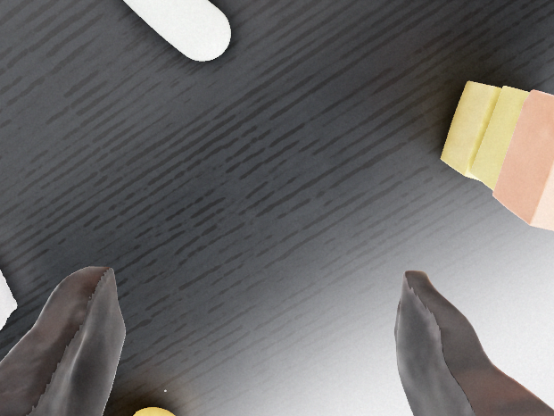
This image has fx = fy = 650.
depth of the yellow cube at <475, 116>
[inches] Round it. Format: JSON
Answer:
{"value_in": 10}
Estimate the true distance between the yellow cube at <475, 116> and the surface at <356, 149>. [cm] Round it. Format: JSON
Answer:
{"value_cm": 5}
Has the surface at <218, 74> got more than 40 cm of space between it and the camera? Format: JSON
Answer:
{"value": false}
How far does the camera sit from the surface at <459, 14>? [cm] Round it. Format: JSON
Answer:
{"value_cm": 26}
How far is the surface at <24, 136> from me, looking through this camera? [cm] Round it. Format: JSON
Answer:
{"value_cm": 27}
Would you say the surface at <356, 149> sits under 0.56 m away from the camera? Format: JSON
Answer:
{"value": true}
